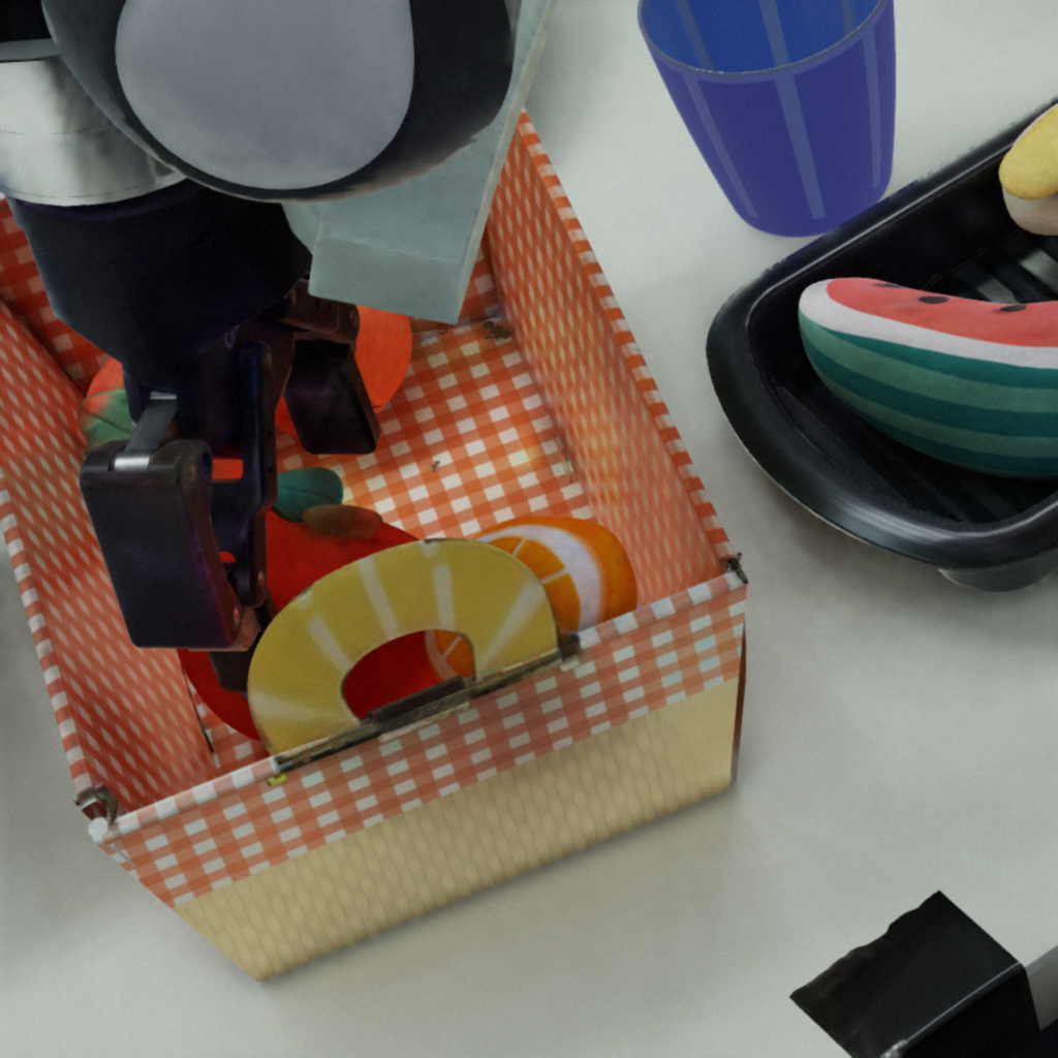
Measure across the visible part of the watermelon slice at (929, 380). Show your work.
Actual size ~ 4.6 cm
Edges: (921, 452), (939, 294)
Size in pixels = sqrt((939 - 921)**2 + (452 - 294)**2) = 159 px
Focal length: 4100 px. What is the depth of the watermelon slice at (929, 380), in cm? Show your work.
Depth = focal length * actual size / size in pixels = 4100 * 4.6 / 159 = 118.6 cm
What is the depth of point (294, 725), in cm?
103.5
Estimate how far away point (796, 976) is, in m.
1.076
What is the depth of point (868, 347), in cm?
116.4
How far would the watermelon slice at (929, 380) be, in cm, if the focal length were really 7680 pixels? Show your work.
Depth = focal length * actual size / size in pixels = 7680 * 4.6 / 159 = 222.2 cm
